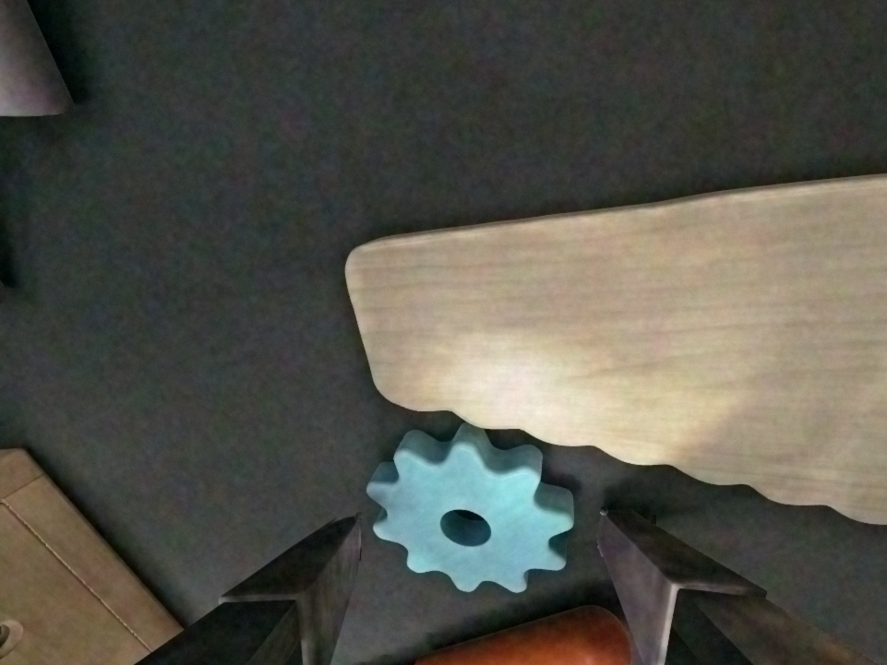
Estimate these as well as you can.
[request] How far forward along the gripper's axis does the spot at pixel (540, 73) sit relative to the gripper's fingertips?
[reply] About 1 cm.
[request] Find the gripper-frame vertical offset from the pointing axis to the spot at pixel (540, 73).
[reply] 9 cm up.
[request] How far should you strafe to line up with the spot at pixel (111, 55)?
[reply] 7 cm to the left.
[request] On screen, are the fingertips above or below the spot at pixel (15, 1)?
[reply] Below.
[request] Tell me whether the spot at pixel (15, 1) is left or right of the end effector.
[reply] Left.
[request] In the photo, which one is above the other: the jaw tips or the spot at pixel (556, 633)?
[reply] The jaw tips.
